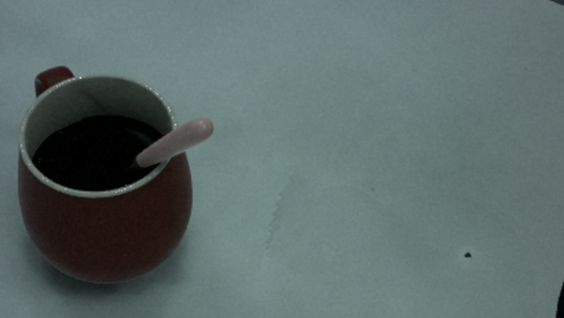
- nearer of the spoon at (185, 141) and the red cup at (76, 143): The spoon.
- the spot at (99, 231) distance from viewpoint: 40.0 cm.
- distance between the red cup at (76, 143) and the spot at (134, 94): 4.2 cm.
